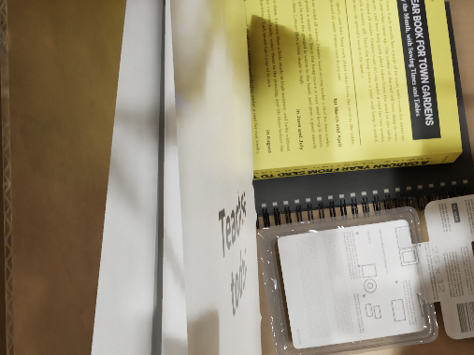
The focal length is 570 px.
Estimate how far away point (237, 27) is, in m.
0.353
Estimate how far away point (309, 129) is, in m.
0.406
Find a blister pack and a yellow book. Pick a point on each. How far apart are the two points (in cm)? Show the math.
Blister pack: pixel (366, 270), depth ≈ 41.5 cm
Yellow book: pixel (333, 52), depth ≈ 41.0 cm
Offset across the image ≈ 15.9 cm
Depth offset = 41.5 − 41.0 = 0.5 cm
Total distance = √(offset across the image² + depth offset²) = √(15.9² + 0.5²) = 15.9 cm
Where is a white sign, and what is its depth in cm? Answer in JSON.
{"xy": [199, 333], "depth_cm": 19.8}
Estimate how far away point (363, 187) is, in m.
0.430
